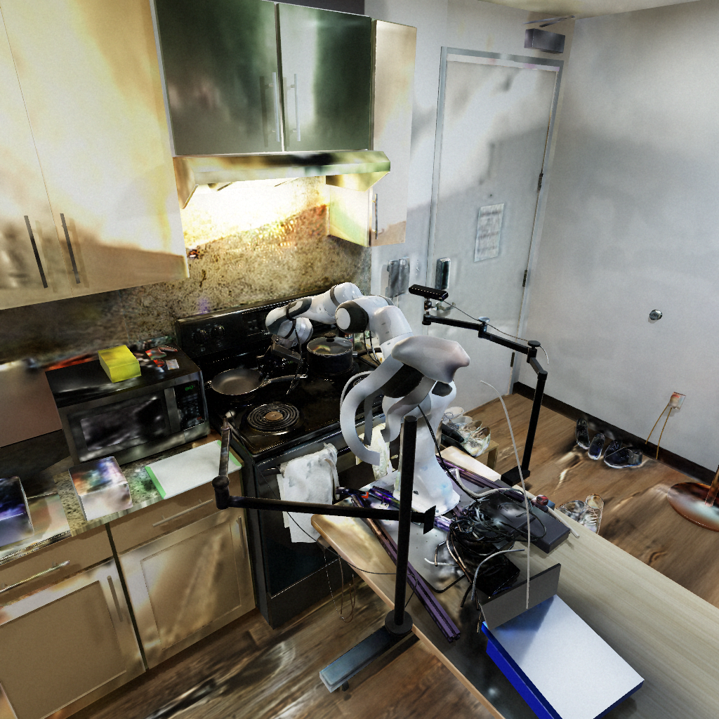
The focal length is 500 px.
### What distance separates the frying pan at pixel (241, 379) from the camera? No need to be exact.
2.1 metres

### What distance separates the white cutting board at pixel (204, 460) from the camera? No need to be exact.
1.7 metres

### What distance separates the shoe at pixel (589, 518) from the camera? No need to be exact.
2.6 metres

### What distance separates the stove drawer at pixel (303, 588) from the camera? No need to be exact.
2.1 metres

### What distance separates the spot at (264, 317) from the camera? No need to be exact.
2.2 metres

### What distance separates the microwave at pixel (102, 411) from the camera? No need to be exact.
1.6 metres

### Is the spot at (230, 427) farther from the camera than the white door at pixel (473, 235), or is it the other way around?
the white door at pixel (473, 235)

### what depth is the spot at (311, 34) at
No need to be exact.
1.6 metres

